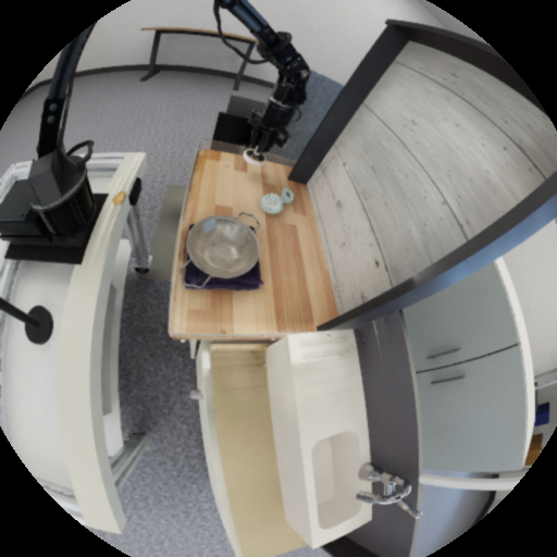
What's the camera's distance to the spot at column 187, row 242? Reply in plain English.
Looks like 25.8 centimeters.
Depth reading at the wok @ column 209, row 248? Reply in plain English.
The camera is 30.0 centimeters from the wok @ column 209, row 248.
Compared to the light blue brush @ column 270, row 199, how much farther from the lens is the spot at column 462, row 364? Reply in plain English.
About 12.3 centimeters.
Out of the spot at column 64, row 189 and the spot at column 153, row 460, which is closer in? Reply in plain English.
I'd say the spot at column 64, row 189.
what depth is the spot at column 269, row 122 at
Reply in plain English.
Estimated at 30.8 centimeters.
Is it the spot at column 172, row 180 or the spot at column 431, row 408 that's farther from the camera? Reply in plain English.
That's the spot at column 172, row 180.
